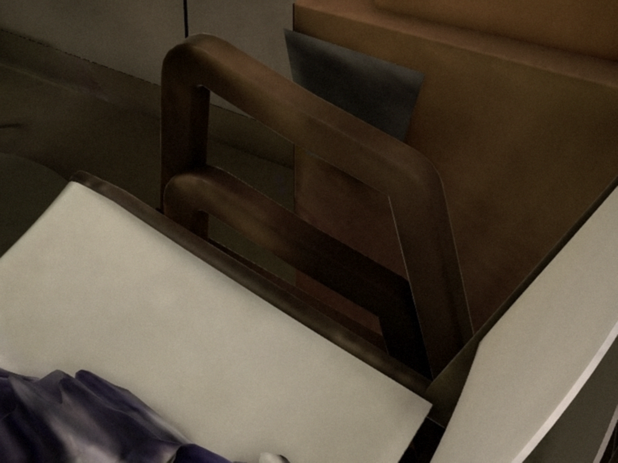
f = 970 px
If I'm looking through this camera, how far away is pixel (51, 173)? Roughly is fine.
1.86 m
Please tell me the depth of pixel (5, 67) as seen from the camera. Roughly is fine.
2.14 m
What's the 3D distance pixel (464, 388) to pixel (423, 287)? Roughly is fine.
0.11 m
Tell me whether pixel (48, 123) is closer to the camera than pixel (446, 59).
no
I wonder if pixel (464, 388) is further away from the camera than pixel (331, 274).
no
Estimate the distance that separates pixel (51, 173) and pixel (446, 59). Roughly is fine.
1.18 m
